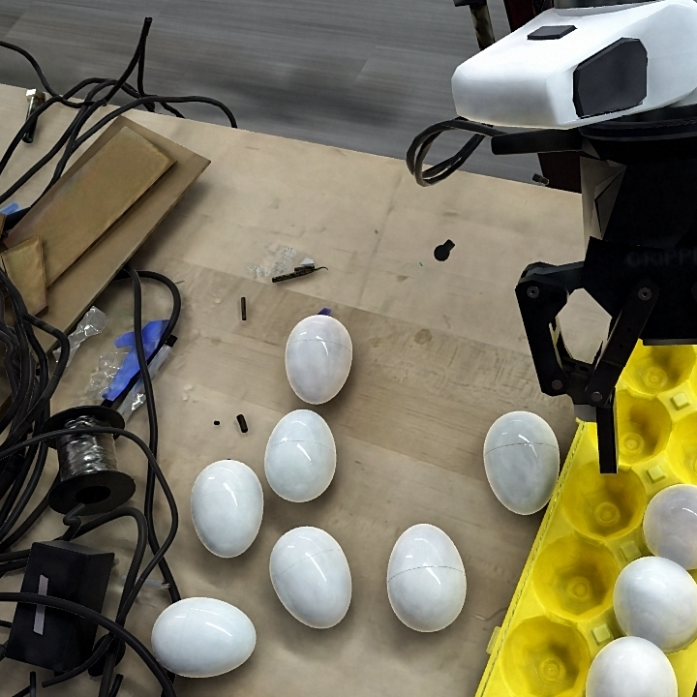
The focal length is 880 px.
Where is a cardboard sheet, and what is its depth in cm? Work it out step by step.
Pixel: (75, 214)
Endpoints: (42, 249), (150, 143)
Size in pixels = sqrt((150 - 42)^2 + (249 - 143)^2) = 151 px
True size ≈ 12.3 cm
Depth = focal length * true size / size in pixels = 880 * 12.3 / 151 = 71.7 cm
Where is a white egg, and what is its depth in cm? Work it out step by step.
Pixel: (296, 453)
Endpoints: (300, 409), (300, 502)
Size in pixels = 502 - 409 = 93 px
True size ≈ 6.0 cm
Depth = focal length * true size / size in pixels = 880 * 6.0 / 93 = 56.8 cm
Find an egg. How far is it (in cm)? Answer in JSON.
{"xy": [677, 533], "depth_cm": 44.6}
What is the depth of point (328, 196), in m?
0.701
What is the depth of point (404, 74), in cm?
210.5
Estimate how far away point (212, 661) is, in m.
0.504
